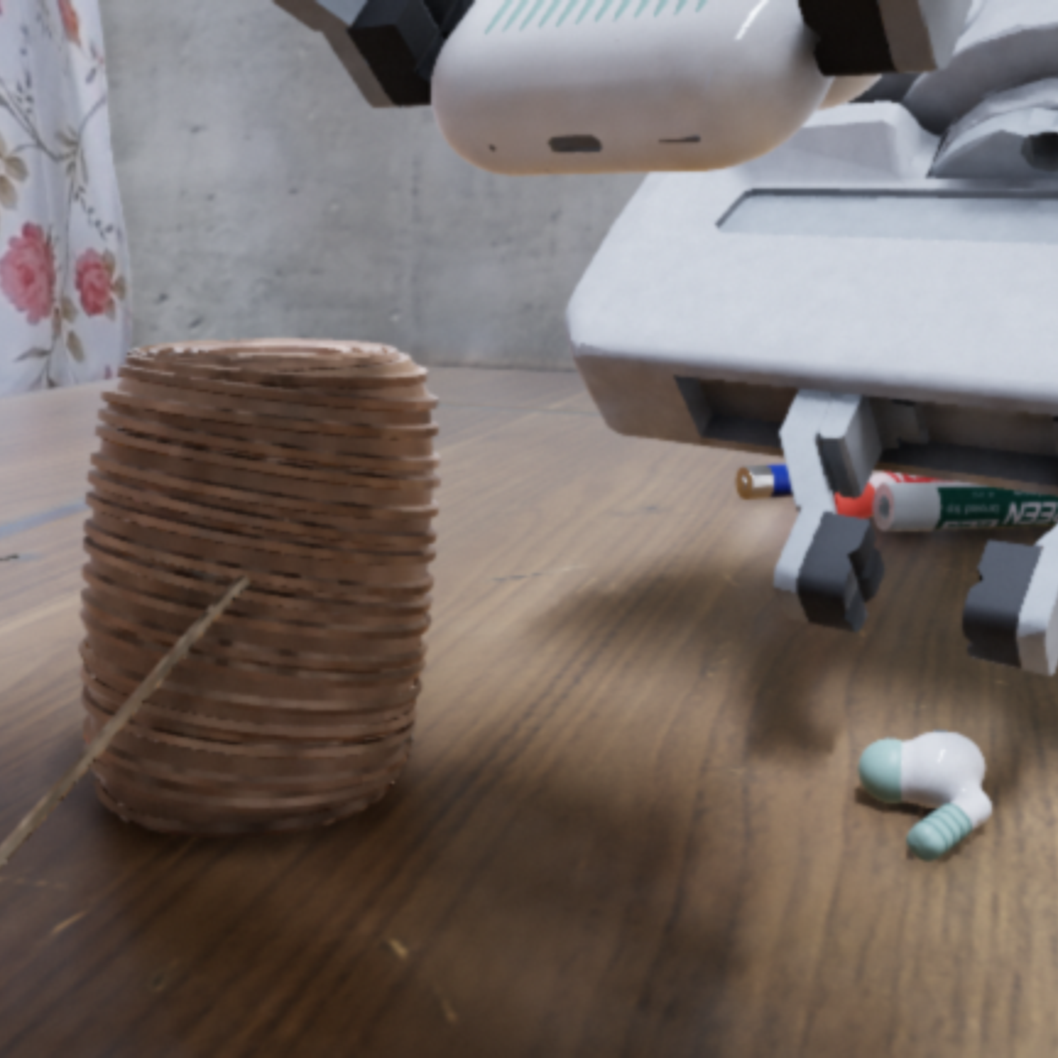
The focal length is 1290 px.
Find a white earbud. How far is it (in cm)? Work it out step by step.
Pixel: (951, 789)
Opposite edges: (899, 739), (969, 833)
Apparent size = √((969 − 899)² + (833 − 739)²) = 117 px
Real size ≈ 2.3 cm
Depth = focal length × real size ÷ apparent size = 1290 × 2.3 ÷ 117 = 25.4 cm
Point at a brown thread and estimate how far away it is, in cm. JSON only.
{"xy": [204, 549], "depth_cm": 22.3}
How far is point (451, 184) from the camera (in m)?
1.01
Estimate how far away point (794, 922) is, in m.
0.21
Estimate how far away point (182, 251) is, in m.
1.11
